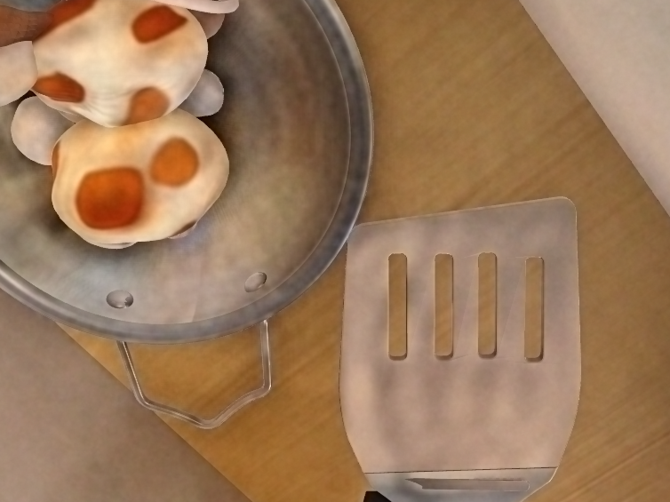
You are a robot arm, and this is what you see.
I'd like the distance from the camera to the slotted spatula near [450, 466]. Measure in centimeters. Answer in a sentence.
I'd estimate 10.0 centimeters.
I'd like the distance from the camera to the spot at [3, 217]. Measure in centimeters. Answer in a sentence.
I'd estimate 16.2 centimeters.
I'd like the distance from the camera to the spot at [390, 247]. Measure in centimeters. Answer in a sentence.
I'd estimate 10.3 centimeters.
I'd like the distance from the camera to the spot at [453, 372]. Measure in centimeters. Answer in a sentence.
I'd estimate 10.1 centimeters.
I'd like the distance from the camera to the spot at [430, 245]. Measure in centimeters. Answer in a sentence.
I'd estimate 10.3 centimeters.
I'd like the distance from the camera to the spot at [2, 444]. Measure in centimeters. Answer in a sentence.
I'd estimate 15.3 centimeters.
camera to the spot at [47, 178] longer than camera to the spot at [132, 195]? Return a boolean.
true
